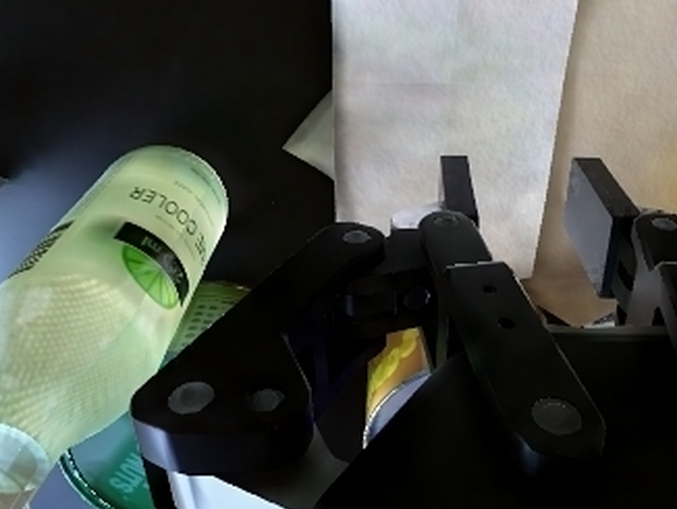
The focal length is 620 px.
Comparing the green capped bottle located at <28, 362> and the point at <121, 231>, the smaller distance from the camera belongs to the green capped bottle located at <28, 362>.
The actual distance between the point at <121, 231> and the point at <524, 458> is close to one hundred forty-nine millimetres.
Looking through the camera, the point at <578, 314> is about two hundred seventy-six millimetres away.
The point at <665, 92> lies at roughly two hundred nineteen millimetres from the camera.
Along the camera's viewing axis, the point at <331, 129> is two hundred thirty-seven millimetres out.
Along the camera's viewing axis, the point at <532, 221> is two hundred forty-six millimetres out.
